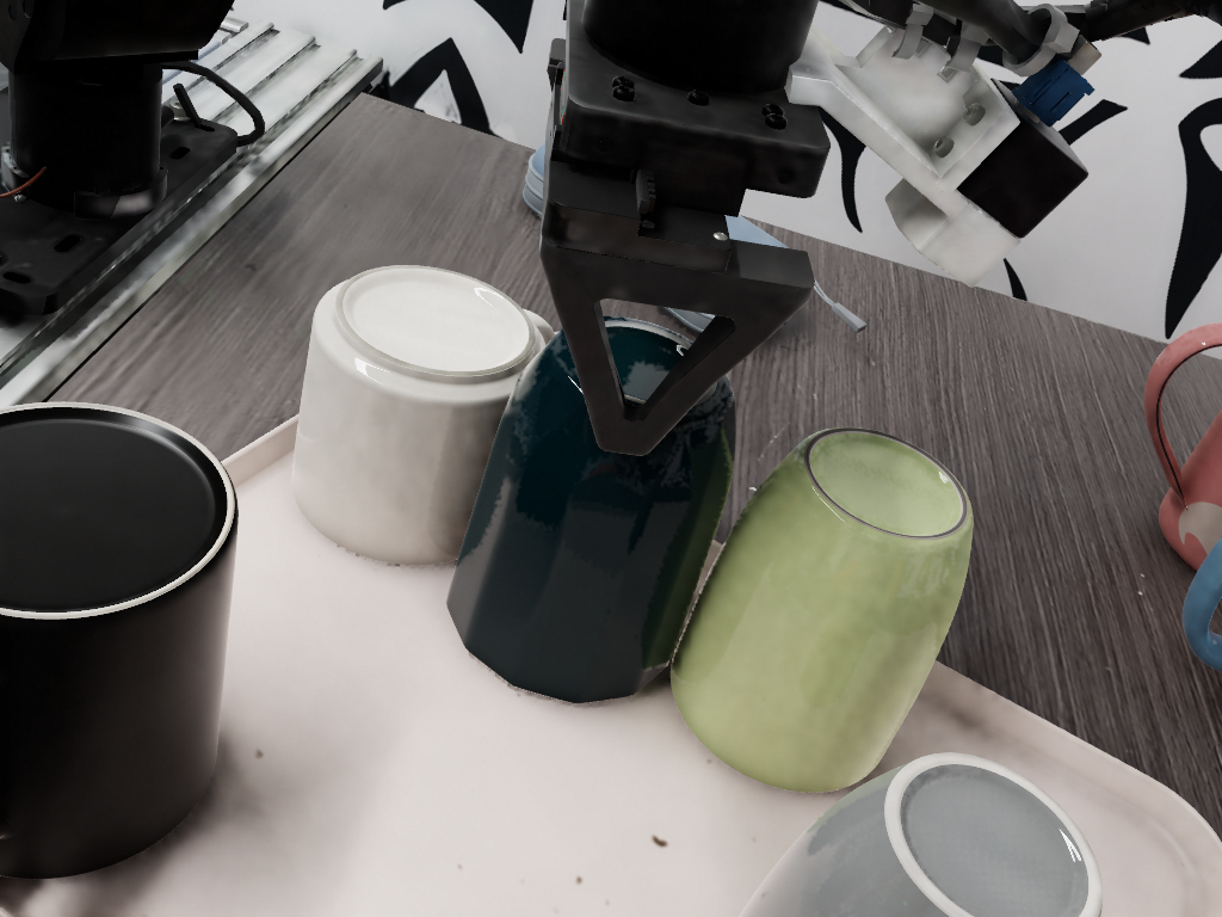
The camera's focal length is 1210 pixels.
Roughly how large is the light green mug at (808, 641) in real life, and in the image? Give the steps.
True size ≈ 12.3 cm
Edges: (742, 774), (909, 442)
Size in the image = √((909 − 742)² + (774 − 442)²) = 372 px
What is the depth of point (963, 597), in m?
0.526
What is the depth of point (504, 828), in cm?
36.7
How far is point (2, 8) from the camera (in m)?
0.482
